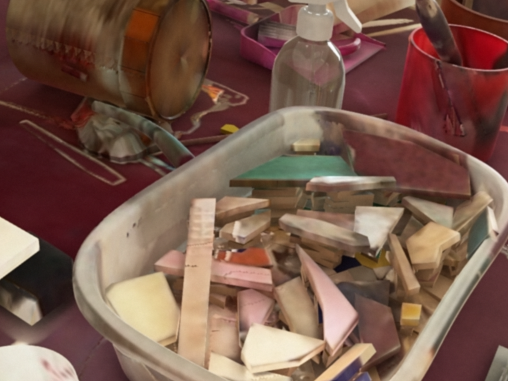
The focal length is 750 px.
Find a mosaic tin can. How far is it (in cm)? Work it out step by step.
Pixel: (136, 20)
Endpoints: (7, 9), (209, 64)
Size in pixels = sqrt((209 - 7)^2 + (64 - 9)^2) = 209 px
Real size ≈ 16.3 cm
Distance from the camera = focal length * real size / size in pixels = 750 * 16.3 / 209 = 58.5 cm
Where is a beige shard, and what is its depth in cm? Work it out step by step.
Pixel: (337, 240)
Endpoints: (280, 218), (370, 246)
Size in pixels = sqrt((370 - 280)^2 + (246 - 218)^2) = 94 px
Real size ≈ 6.0 cm
Distance from the camera = focal length * real size / size in pixels = 750 * 6.0 / 94 = 47.9 cm
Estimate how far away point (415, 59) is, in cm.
60.9
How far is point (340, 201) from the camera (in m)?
0.519
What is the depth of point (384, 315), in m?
0.442
